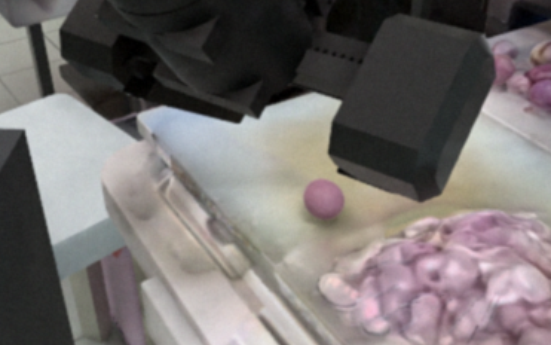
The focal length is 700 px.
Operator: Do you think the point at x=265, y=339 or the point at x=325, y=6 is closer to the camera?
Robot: the point at x=325, y=6
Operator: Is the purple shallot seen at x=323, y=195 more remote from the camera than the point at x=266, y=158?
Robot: no
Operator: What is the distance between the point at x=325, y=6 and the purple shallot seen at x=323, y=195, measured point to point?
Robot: ~140 mm
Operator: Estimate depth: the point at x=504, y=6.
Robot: ~913 mm
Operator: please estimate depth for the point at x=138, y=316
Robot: ~1010 mm
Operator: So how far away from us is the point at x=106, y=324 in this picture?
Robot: ~1147 mm
